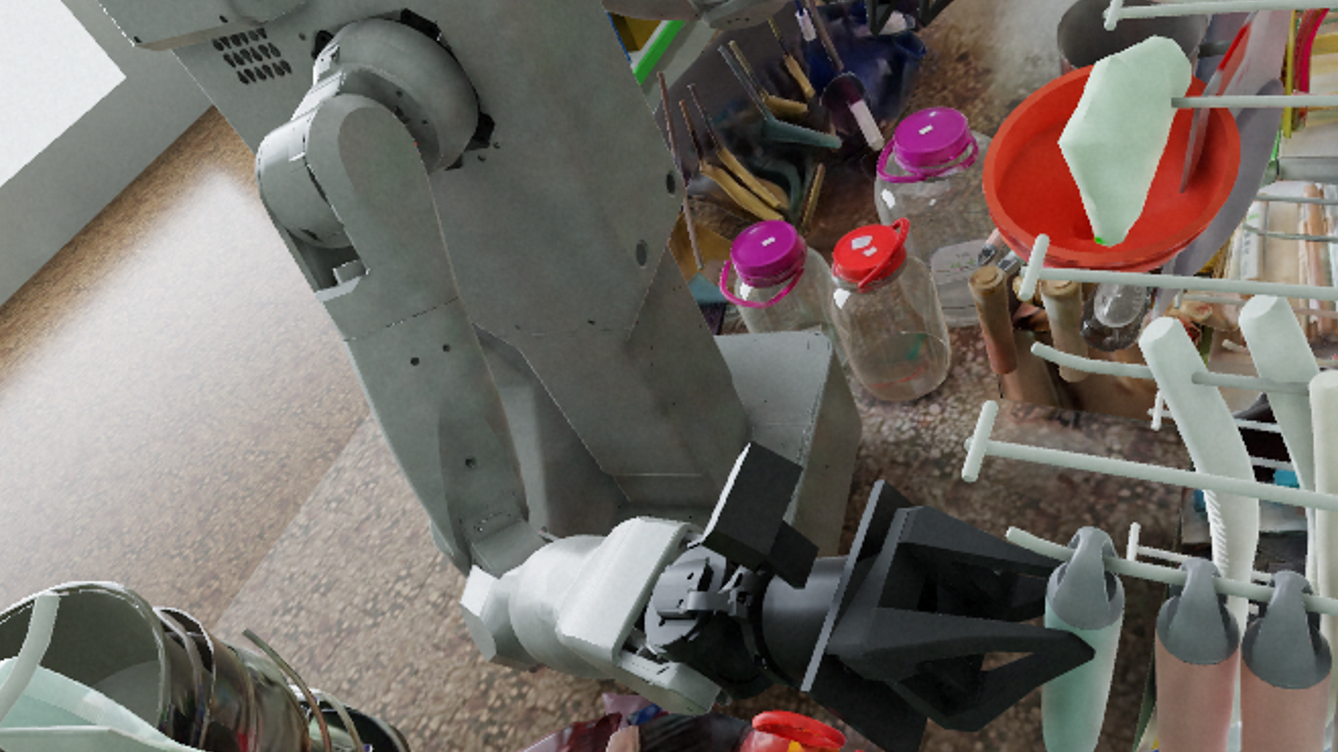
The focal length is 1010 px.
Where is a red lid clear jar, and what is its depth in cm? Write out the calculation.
Position in the image: (895, 309)
Endpoints: (839, 340), (943, 311)
Apparent size = sqrt((943 - 839)^2 + (340 - 311)^2) = 108 px
Actual size: about 17.4 cm
Depth = focal length * actual size / apparent size = 1010 * 17.4 / 108 = 162.7 cm
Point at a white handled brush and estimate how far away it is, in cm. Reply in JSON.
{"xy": [1206, 417], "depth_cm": 37.1}
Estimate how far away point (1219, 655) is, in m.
0.33
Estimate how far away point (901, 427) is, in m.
1.69
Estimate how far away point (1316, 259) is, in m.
1.36
